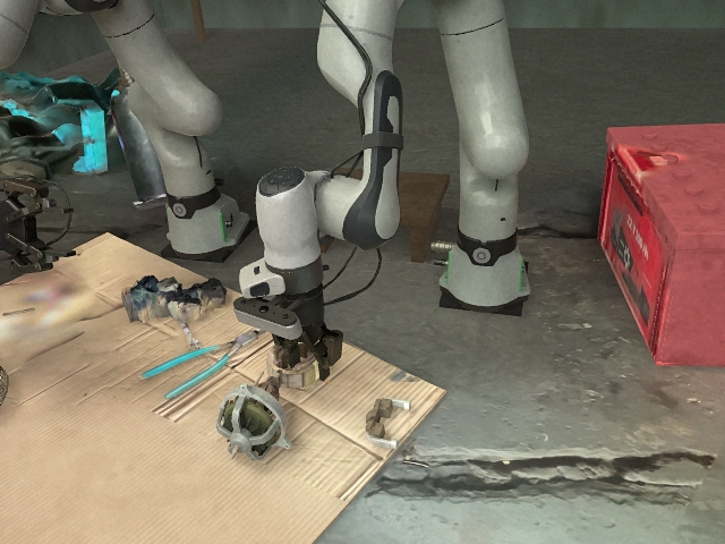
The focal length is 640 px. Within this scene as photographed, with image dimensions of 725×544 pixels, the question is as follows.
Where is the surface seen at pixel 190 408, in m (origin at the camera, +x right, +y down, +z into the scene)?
(-0.292, 0.232, 1.088)

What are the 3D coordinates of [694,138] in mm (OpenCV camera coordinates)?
(671, -269, 1290)

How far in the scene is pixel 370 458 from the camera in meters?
0.971

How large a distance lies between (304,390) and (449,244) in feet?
1.540

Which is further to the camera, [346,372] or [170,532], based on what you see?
[346,372]

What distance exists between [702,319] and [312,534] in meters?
0.723

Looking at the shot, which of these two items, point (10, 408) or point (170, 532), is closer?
point (170, 532)

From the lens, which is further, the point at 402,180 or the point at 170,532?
the point at 402,180

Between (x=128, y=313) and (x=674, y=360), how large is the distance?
1.045m

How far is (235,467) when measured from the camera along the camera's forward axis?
38.23 inches

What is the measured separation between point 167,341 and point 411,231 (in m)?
0.574

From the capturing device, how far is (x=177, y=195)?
145.1 centimetres

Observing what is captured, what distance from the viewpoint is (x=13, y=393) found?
1147 millimetres

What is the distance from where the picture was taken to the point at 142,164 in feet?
5.851

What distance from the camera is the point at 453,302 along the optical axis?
130.8 cm

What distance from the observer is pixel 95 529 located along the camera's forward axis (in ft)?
2.917

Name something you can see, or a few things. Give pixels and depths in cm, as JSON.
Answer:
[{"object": "motor bracket", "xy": [374, 432], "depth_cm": 98.7}, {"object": "teal handled pliers", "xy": [248, 334], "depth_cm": 124.4}, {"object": "cloth rag", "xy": [169, 297], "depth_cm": 129.6}, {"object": "rotor", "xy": [248, 428], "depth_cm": 96.0}]

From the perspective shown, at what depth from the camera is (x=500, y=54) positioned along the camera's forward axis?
104.4 cm
